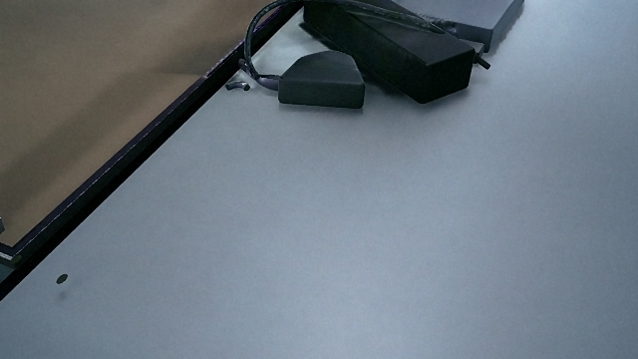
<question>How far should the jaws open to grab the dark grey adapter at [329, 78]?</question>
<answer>0.076 meters</answer>
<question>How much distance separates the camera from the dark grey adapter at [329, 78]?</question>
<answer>0.652 meters</answer>
